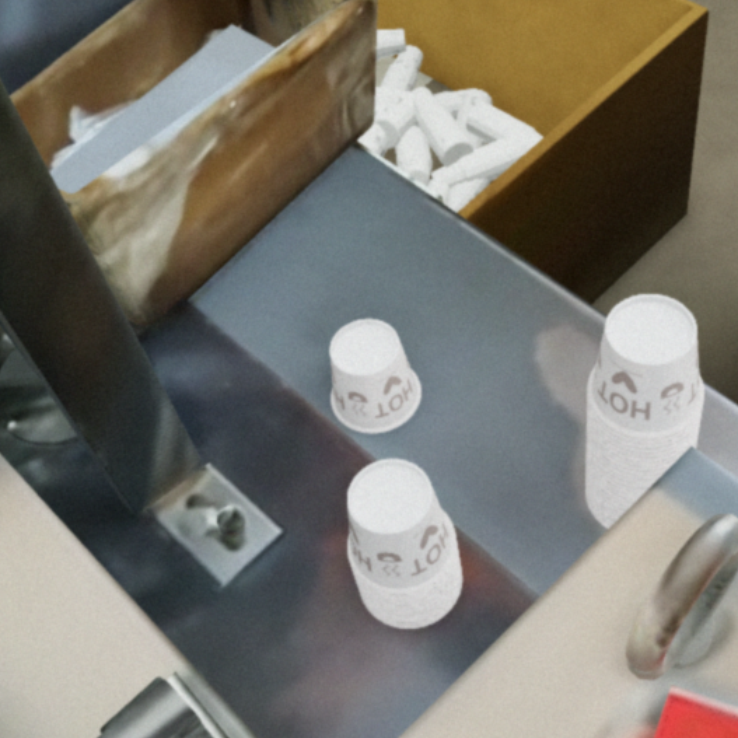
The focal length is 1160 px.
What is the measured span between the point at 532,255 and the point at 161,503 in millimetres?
797

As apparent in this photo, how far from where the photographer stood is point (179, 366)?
631 millimetres

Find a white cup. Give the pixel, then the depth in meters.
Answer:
(371, 384), 0.571 meters

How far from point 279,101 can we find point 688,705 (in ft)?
1.447

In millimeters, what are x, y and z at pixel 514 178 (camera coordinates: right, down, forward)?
(149, -195, 1183)

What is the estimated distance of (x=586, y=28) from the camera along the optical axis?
144.5cm

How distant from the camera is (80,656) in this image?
345 mm

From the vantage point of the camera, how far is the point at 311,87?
662 millimetres

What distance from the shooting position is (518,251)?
1.267 m

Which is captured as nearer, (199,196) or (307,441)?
(307,441)

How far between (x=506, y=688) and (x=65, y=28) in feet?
1.708

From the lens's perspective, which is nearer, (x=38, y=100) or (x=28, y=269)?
(x=28, y=269)

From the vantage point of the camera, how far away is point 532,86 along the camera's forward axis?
1601mm

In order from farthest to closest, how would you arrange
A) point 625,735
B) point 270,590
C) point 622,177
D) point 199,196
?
point 622,177 → point 199,196 → point 270,590 → point 625,735

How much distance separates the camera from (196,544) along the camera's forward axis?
0.560 meters

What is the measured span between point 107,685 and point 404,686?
0.199 m

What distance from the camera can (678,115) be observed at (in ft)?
4.495

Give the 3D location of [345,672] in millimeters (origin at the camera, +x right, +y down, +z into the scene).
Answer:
(-11, 134, 517)
